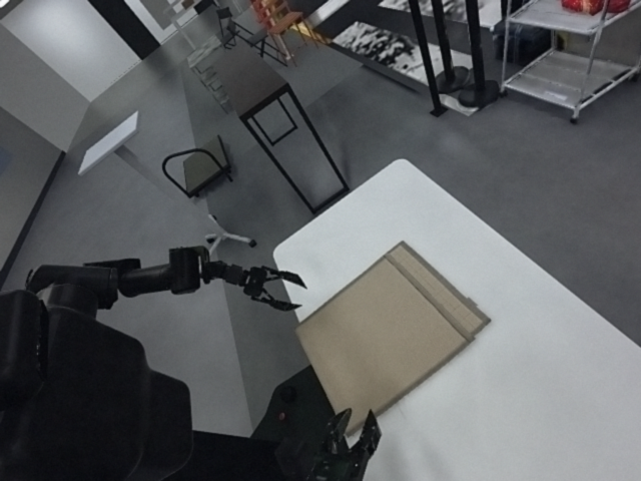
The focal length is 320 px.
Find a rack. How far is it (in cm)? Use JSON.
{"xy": [587, 74], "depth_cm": 160.3}
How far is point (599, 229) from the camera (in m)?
1.450
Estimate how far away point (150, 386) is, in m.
0.608
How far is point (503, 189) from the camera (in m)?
1.788
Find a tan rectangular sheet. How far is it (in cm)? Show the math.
Location: (362, 322)
Opposite edges: (321, 384), (449, 281)
Apparent size = √((449 − 321)² + (384 − 281)²) = 164 px
Real size ≈ 42.6 cm
Distance from the camera = focal length × real size / apparent size = 320 × 42.6 / 164 = 83.1 cm
